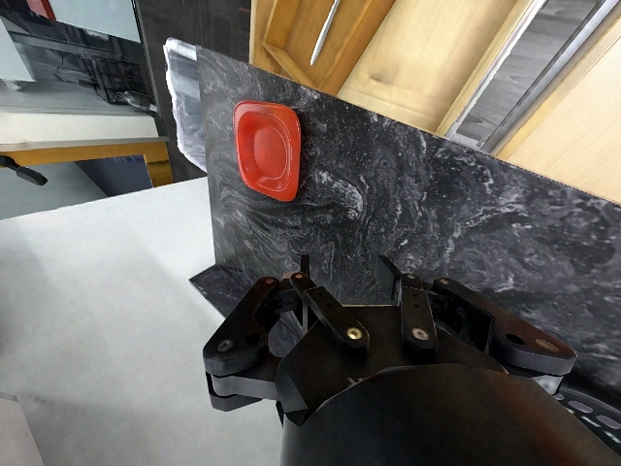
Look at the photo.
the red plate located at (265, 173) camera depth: 36.3 cm
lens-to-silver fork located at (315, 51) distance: 35.3 cm
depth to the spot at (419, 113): 31.8 cm
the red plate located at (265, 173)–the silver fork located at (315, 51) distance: 24.5 cm
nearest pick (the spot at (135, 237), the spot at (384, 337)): the spot at (384, 337)
